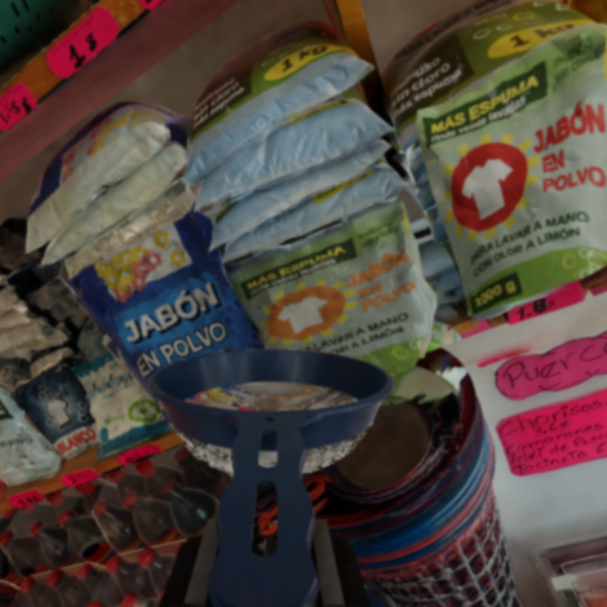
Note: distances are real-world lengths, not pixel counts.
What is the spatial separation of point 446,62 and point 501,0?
126mm

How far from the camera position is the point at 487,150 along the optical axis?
0.37 metres

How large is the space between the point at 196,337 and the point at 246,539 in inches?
14.50

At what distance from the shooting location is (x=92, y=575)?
678 mm

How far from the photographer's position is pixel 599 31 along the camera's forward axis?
348 mm

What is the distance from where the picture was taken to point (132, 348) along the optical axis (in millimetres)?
470

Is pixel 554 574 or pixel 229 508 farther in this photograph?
pixel 554 574

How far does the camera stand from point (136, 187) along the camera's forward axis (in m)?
0.43

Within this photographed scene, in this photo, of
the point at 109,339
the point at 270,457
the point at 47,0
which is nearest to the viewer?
the point at 270,457

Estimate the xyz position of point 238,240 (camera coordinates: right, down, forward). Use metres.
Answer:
(-0.062, -0.055, 0.426)

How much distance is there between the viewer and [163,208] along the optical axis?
0.44m

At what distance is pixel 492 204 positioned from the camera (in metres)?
0.39

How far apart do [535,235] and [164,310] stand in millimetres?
347

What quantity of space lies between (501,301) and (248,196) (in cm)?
25.2

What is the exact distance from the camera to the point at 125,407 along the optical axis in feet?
1.86

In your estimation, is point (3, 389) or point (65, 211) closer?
point (65, 211)

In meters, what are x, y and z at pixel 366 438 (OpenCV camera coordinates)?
(0.082, 0.183, 0.584)
